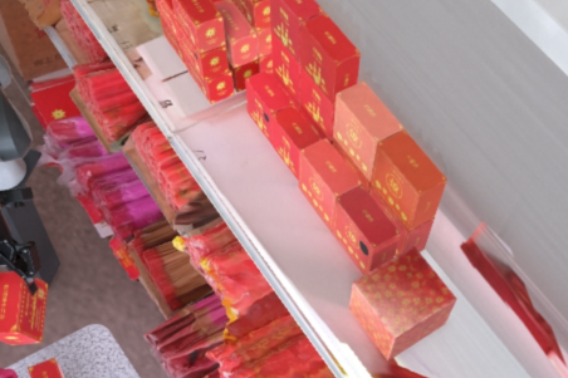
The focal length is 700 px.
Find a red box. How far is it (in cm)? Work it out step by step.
Position in the image: (19, 320)
Endpoints: (12, 345), (21, 279)
Span in the image = sqrt((21 - 12)^2 + (345 - 279)^2) = 67 px
True span ≈ 13.2 cm
Depth = focal length * true span / span in the image = 700 * 13.2 / 67 = 137.9 cm
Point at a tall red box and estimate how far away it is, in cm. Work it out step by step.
Position in the image: (317, 49)
Endpoints: (300, 25), (352, 85)
Span in the image = sqrt((352 - 300)^2 + (85 - 25)^2) = 79 px
True span ≈ 14.7 cm
Depth = focal length * true span / span in the image = 700 * 14.7 / 79 = 130.3 cm
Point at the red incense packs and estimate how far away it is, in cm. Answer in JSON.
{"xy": [219, 240], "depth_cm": 176.3}
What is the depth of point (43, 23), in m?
2.184
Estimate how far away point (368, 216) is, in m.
1.407
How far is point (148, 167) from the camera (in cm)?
200.1
